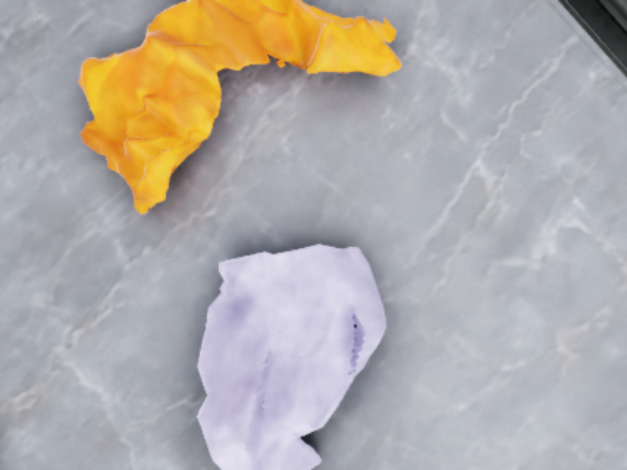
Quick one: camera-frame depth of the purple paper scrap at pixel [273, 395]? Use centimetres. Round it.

14 cm

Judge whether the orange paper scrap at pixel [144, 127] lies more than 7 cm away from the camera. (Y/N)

Y

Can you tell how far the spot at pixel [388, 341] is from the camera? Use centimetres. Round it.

16 cm

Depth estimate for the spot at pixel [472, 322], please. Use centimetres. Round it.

16 cm

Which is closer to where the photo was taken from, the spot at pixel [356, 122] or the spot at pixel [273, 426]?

the spot at pixel [273, 426]

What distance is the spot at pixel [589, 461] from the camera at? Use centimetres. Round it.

16 cm

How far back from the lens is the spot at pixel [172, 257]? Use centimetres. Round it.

16 cm

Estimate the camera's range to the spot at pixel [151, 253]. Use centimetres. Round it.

16 cm

